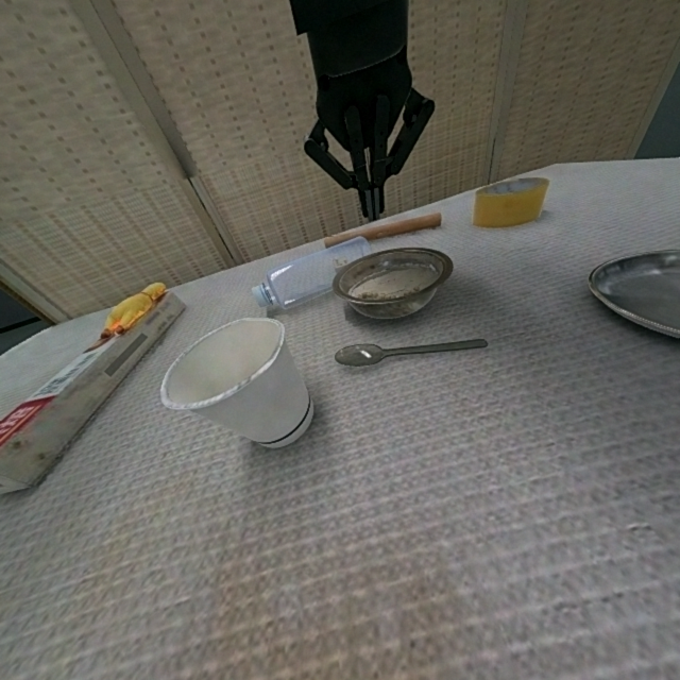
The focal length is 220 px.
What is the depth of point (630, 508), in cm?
9.9
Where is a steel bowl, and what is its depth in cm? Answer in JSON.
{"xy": [354, 278], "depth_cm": 29.6}
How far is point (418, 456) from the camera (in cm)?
13.6
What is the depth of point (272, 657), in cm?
9.2
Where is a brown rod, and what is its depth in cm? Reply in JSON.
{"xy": [370, 235], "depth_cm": 45.2}
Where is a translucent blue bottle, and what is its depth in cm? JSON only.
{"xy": [321, 267], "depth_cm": 29.5}
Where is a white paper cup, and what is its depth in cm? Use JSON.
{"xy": [278, 406], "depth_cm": 13.4}
